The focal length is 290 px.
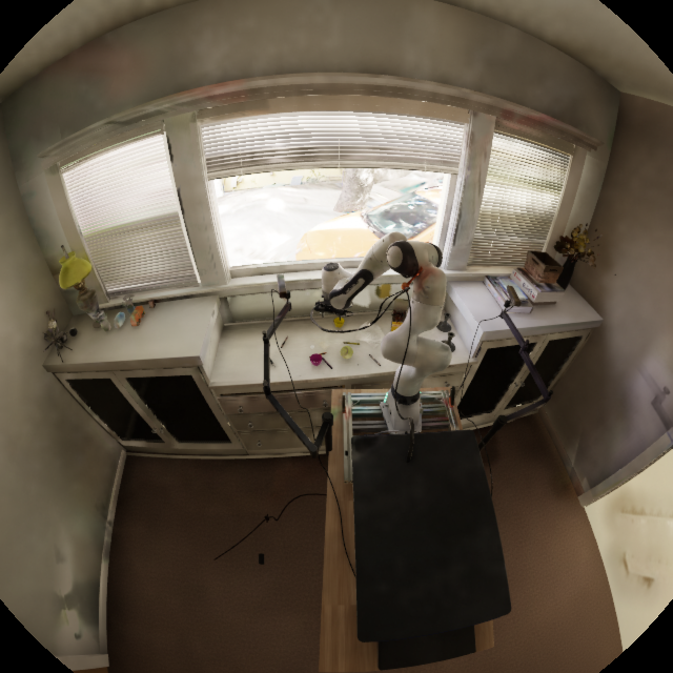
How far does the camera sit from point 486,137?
1.035 metres

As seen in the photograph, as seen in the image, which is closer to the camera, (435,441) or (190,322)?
(435,441)

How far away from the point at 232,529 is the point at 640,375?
2744mm

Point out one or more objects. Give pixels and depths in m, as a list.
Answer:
- drawer (263, 422): 1.593 m
- black rectangular slab (410, 584): 0.586 m
- cupboard door (163, 389): 1.357 m

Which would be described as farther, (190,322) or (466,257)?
(466,257)

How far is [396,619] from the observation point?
0.508 metres

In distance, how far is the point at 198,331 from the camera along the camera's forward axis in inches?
50.46

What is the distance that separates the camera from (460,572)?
594 millimetres

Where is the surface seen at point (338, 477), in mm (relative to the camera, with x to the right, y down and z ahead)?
(6, 544, 1043)

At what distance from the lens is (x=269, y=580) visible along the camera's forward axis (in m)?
1.290

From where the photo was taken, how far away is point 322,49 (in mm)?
764

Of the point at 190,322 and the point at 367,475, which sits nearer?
the point at 367,475

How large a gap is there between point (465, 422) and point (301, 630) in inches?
70.89

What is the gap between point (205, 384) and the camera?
1.342 meters

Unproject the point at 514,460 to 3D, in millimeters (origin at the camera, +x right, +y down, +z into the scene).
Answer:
(1368, 948, 1831)

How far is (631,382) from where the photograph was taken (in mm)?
1166

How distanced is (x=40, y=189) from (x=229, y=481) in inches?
85.52

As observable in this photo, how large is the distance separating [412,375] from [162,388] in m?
1.243
